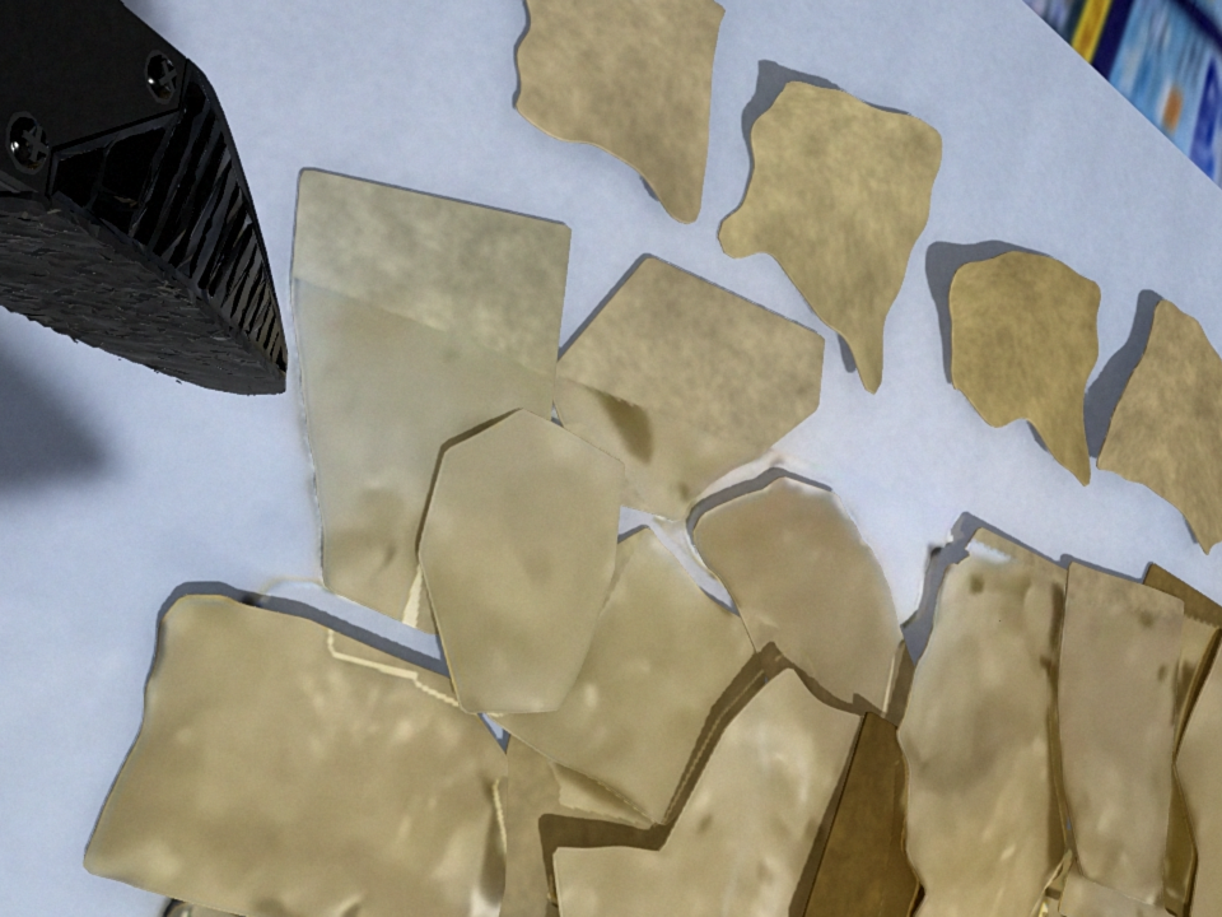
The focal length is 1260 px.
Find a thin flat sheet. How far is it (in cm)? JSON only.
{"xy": [489, 590], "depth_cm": 33.6}
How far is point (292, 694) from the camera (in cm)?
30.8
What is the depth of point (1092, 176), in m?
0.504
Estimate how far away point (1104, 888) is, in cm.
44.0
